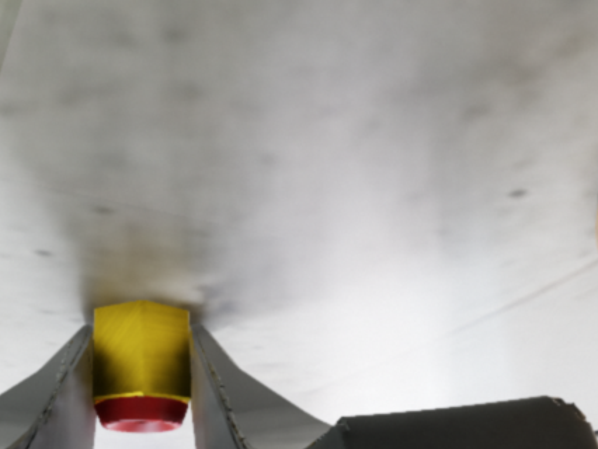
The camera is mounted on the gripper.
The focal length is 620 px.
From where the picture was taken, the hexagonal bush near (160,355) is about 13 cm away.
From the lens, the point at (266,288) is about 13 cm away.
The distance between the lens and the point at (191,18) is 6 cm.
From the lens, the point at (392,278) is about 13 cm away.
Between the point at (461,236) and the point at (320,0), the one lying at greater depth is the point at (461,236).
